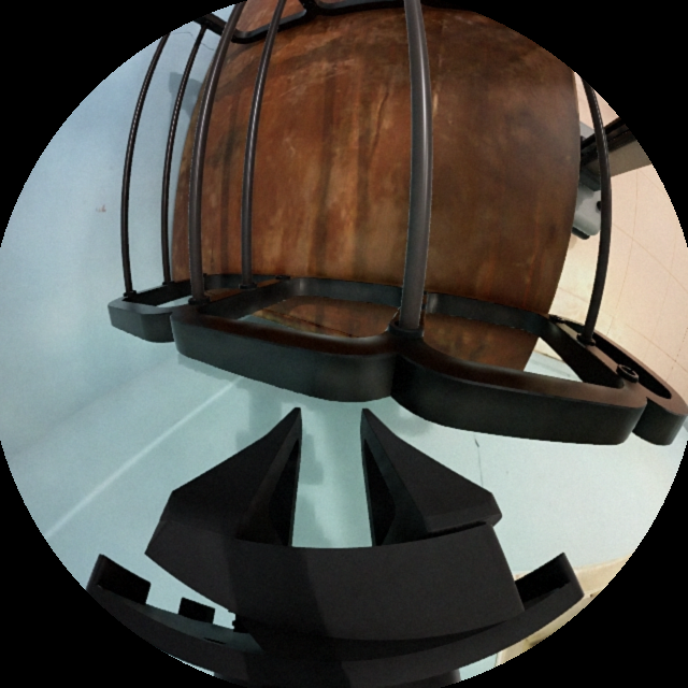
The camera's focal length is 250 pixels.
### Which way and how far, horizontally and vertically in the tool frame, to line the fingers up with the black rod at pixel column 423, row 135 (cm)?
Right 4.2 centimetres / up 13.1 centimetres

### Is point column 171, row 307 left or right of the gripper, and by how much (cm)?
Left 11.7 centimetres

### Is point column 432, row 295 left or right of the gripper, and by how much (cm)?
Right 10.0 centimetres

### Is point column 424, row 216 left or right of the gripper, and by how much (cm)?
Right 4.1 centimetres

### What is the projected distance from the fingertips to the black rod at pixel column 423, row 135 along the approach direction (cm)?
1.8 centimetres

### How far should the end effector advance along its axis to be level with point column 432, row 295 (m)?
0.137 metres

